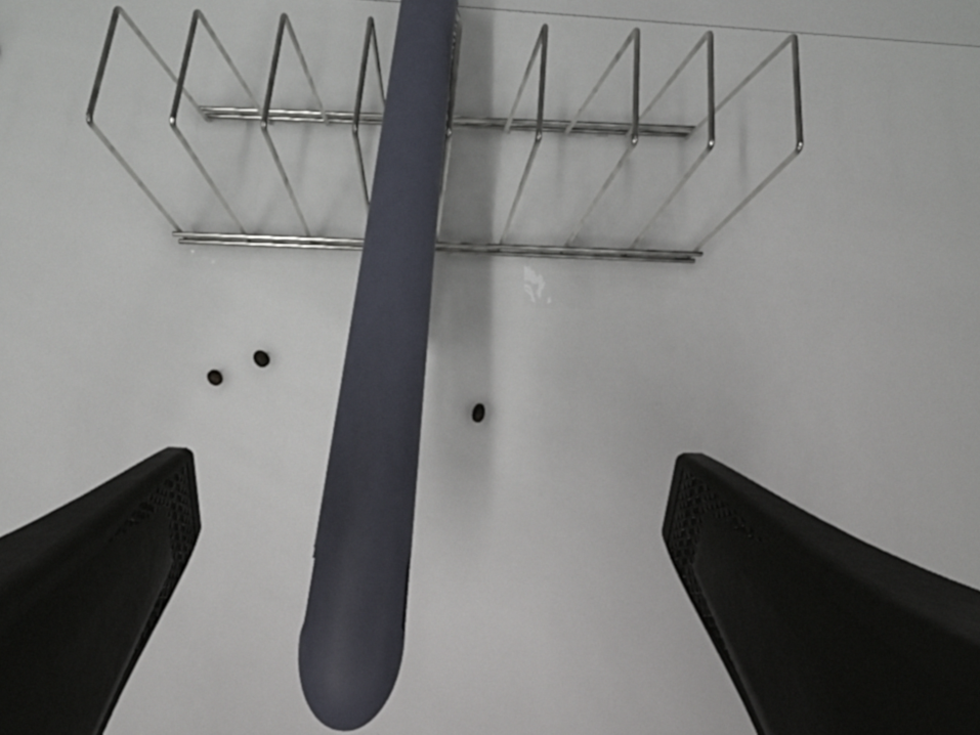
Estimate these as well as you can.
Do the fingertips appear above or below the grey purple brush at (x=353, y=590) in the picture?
Above.

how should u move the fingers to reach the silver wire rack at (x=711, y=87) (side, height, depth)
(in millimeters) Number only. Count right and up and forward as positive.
[118, 91, 150]

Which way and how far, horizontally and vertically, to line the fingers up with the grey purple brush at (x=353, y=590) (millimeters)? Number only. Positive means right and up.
[-20, -45]

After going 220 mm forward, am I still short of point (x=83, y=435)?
No.

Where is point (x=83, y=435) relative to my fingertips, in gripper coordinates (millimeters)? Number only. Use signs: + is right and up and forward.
[-185, -81, 164]

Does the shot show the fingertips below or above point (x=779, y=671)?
Above.

